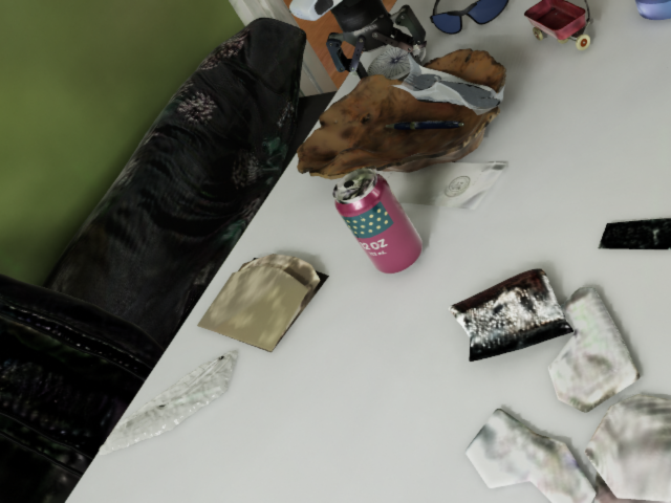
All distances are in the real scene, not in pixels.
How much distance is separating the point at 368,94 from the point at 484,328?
546mm

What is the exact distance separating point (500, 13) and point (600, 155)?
17.44 inches

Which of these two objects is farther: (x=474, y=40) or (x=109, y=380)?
(x=474, y=40)

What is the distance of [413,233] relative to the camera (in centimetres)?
94.8

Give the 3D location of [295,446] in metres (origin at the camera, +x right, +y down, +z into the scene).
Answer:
(-0.042, 0.205, 0.846)

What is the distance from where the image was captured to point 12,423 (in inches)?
42.88

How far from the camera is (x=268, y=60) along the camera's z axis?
1769 millimetres

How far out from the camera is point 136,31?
1741 mm

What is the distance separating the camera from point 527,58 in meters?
1.16

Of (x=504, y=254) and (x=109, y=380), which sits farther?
(x=109, y=380)

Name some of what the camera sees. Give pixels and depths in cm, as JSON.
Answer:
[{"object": "pink soda can", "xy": [362, 214], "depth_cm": 89.9}, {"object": "black strip", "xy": [653, 238], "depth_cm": 80.4}, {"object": "dark small packet", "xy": [522, 321], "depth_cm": 78.8}, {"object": "white sachet", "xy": [532, 452], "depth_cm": 69.8}]

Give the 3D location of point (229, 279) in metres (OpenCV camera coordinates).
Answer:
(-0.147, 0.038, 1.112)

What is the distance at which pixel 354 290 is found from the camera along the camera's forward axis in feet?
3.21

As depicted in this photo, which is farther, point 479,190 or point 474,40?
point 474,40

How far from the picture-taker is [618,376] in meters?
0.71

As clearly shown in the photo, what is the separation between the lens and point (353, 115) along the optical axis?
3.984 feet

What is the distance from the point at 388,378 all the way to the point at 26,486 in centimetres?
54.8

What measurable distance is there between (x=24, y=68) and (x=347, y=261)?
88.2 centimetres
